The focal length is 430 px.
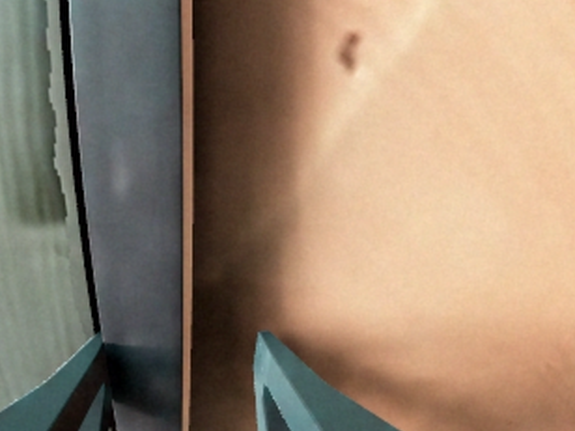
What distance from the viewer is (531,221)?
10.7 centimetres

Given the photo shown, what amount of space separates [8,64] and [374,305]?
105mm

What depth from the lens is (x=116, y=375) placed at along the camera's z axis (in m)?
0.098

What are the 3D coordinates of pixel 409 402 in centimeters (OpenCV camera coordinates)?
(4.5, 6.1, 13.3)

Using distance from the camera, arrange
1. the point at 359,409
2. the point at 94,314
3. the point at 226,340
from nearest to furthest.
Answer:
the point at 359,409 < the point at 94,314 < the point at 226,340

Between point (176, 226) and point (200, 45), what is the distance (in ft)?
0.125

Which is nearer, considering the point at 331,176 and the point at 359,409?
the point at 359,409

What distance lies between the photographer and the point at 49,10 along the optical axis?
64 millimetres

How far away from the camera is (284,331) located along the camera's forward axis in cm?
11.6

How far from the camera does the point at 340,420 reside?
2.62 inches

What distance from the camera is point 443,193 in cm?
10.2

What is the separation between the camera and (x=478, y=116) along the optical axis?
9.5 cm

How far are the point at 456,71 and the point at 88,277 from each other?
0.097 m

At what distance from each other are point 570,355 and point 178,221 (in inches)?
5.80

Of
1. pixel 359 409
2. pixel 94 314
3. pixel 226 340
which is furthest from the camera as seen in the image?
pixel 226 340

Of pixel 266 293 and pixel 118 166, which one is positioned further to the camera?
pixel 266 293

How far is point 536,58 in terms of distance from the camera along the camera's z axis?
0.089 metres

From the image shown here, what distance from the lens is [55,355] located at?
98mm

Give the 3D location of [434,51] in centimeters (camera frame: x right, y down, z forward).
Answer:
(3.4, -3.6, 8.8)

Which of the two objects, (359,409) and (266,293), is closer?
(359,409)

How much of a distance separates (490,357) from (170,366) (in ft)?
0.335

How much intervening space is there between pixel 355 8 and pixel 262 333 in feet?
0.266

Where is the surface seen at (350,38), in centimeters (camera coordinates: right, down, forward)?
(1.5, -3.7, 8.6)
